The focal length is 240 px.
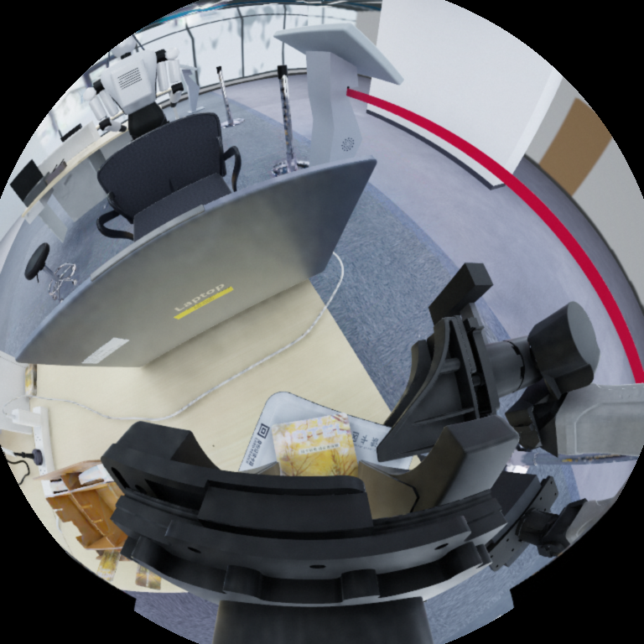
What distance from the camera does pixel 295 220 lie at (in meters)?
0.186

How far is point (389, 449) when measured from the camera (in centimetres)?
15.0

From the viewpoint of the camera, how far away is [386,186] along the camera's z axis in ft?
5.438

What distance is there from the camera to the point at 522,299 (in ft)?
4.221

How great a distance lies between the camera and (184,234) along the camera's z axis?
12.5 centimetres

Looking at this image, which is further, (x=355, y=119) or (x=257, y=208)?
(x=355, y=119)

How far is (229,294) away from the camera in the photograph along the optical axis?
263 mm

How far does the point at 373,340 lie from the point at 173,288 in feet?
3.383

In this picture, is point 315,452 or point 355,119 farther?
point 355,119

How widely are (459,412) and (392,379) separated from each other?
955 mm

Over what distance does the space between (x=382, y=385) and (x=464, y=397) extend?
36.66 inches

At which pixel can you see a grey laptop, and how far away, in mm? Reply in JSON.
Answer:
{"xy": [164, 290], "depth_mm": 168}

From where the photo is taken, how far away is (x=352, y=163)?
0.143 metres

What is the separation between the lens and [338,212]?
208 millimetres

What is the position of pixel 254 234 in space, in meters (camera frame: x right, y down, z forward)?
(-0.053, -0.069, 0.173)

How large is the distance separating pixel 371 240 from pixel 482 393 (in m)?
1.363

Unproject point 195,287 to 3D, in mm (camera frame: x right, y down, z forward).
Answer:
(-117, -32, 198)

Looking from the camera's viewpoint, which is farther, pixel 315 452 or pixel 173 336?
pixel 173 336
